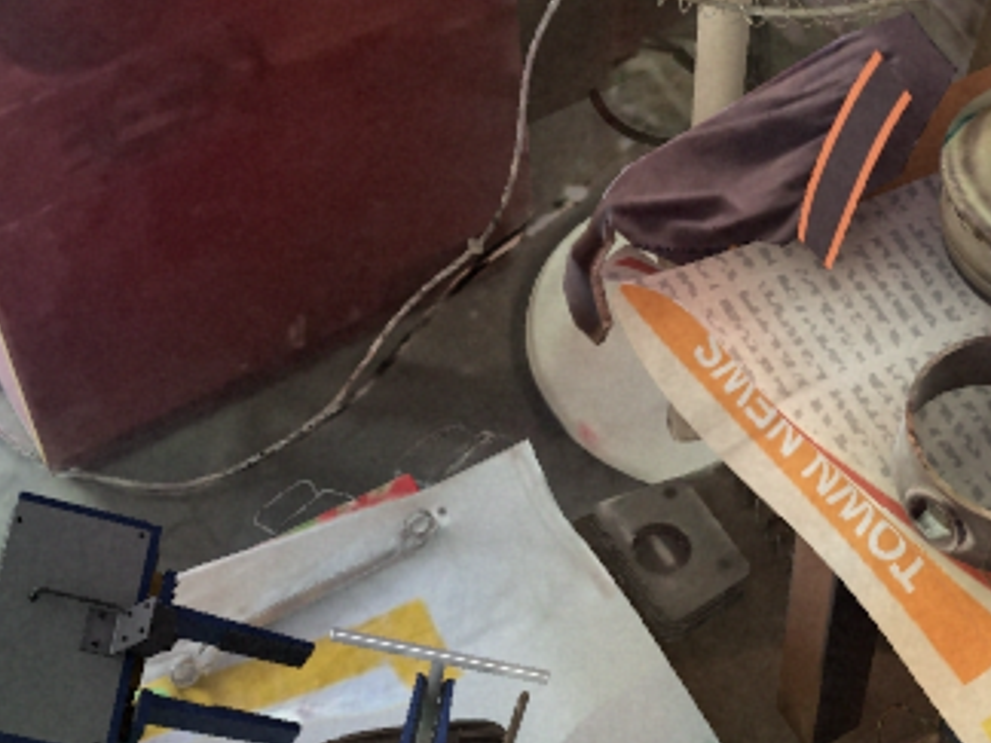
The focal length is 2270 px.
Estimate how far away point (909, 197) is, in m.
1.37
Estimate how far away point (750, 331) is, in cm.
130.7
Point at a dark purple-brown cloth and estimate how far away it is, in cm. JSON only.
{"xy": [692, 191], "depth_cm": 135.8}
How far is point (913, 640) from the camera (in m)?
1.25
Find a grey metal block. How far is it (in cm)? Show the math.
Position in the image: (656, 521)
Opposite edges: (628, 492), (717, 617)
Apparent size = √((717 − 628)² + (617 − 492)²) = 153 px
Real size ≈ 12.8 cm
Depth = focal length × real size ÷ apparent size = 2270 × 12.8 ÷ 153 = 189.9 cm
